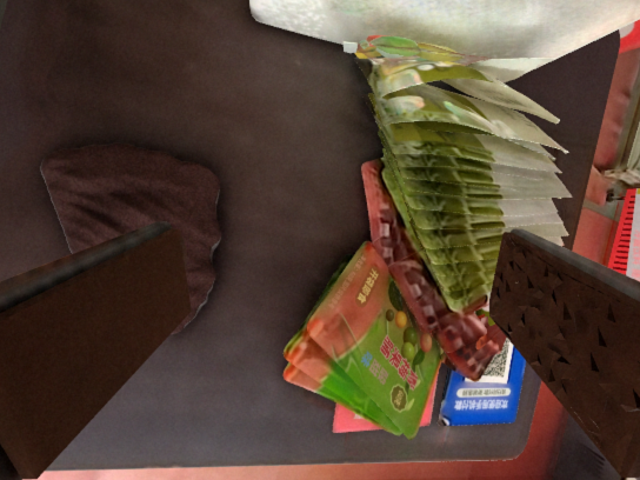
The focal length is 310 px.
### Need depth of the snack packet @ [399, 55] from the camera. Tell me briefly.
The distance between the lens and the snack packet @ [399, 55] is 23.7 centimetres.

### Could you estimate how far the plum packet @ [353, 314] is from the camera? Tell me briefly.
In this image, the depth of the plum packet @ [353, 314] is roughly 25.3 centimetres.

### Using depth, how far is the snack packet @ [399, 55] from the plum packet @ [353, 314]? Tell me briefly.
The distance separating the snack packet @ [399, 55] and the plum packet @ [353, 314] is roughly 20.8 centimetres.

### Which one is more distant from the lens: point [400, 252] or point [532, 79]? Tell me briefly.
Looking at point [400, 252] and point [532, 79], the one further back is point [532, 79].

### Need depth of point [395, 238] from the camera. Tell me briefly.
Seen from the camera, point [395, 238] lies at a depth of 30.0 centimetres.

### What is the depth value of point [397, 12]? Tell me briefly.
Point [397, 12] has a depth from the camera of 23.4 centimetres.

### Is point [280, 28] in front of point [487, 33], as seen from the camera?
No.

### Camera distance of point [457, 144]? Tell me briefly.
The range from the camera to point [457, 144] is 25.4 centimetres.

